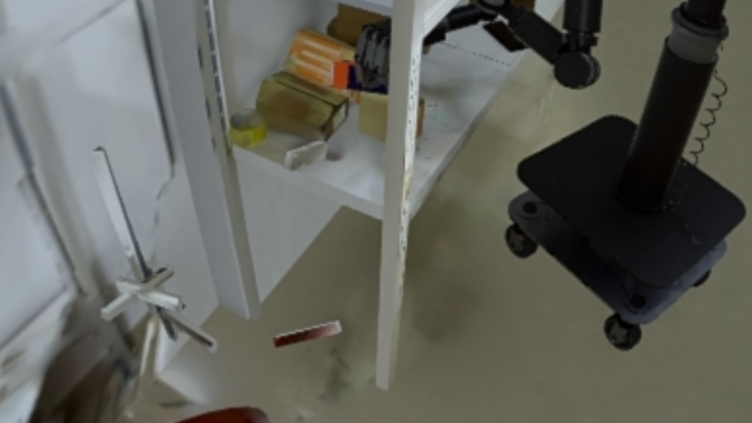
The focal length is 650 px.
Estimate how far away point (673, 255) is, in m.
1.74
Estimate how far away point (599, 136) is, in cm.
215.8
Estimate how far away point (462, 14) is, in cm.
140.9
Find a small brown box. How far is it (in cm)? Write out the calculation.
Location: (287, 97)
Endpoints: (258, 91), (340, 124)
Apparent size = √((340 − 258)² + (124 − 91)²) = 88 px
Actual size ≈ 22.0 cm
Depth = focal length × actual size / apparent size = 650 × 22.0 / 88 = 162.5 cm
